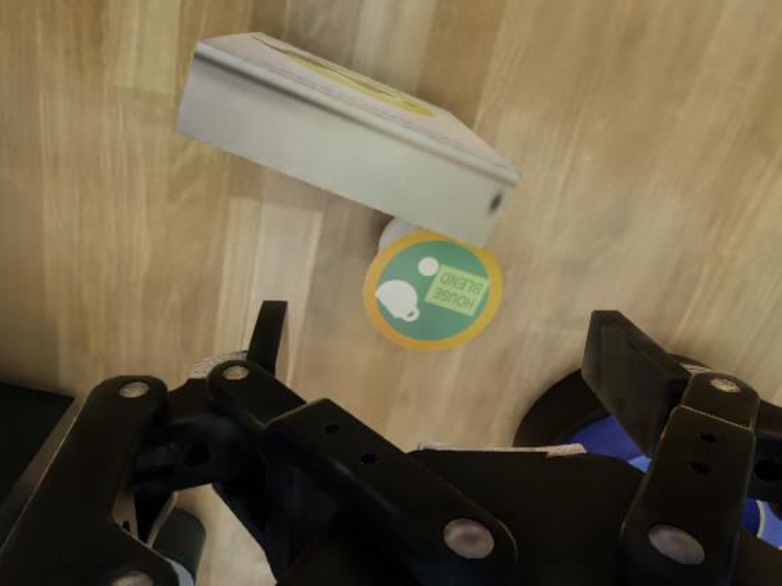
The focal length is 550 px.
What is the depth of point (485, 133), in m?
0.23
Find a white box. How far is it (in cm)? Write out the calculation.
Location: (352, 111)
Opposite edges: (188, 70), (510, 195)
Apparent size = sqrt((510 - 188)^2 + (195 - 70)^2) = 345 px
Actual size: about 8.1 cm
Depth = focal length * actual size / apparent size = 550 * 8.1 / 345 = 12.9 cm
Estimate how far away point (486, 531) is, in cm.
6.8
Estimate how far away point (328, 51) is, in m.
0.21
